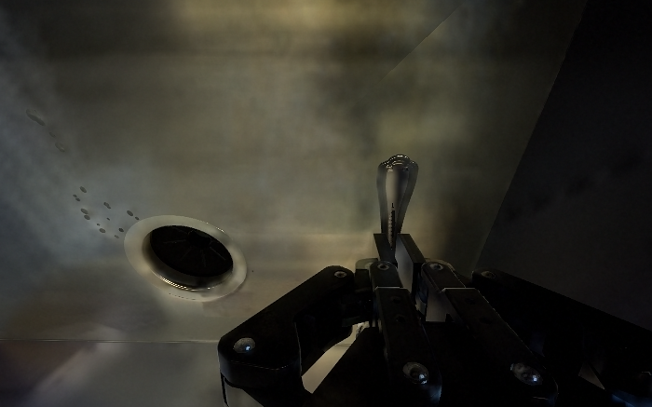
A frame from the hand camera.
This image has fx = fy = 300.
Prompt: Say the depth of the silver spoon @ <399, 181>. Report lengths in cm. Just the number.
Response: 14.7

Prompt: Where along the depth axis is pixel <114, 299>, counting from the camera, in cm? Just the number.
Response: 32.2

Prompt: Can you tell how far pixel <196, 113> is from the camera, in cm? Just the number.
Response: 19.9

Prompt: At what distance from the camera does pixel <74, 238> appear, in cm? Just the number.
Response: 27.1

